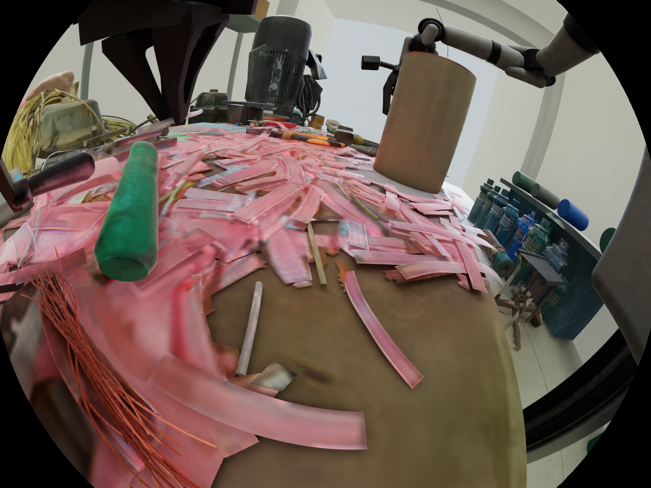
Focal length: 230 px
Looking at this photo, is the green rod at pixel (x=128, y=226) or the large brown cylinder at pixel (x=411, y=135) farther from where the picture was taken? The large brown cylinder
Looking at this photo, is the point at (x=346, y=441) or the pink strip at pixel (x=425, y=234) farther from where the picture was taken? The pink strip at pixel (x=425, y=234)
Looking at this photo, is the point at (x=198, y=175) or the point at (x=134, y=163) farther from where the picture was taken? The point at (x=198, y=175)
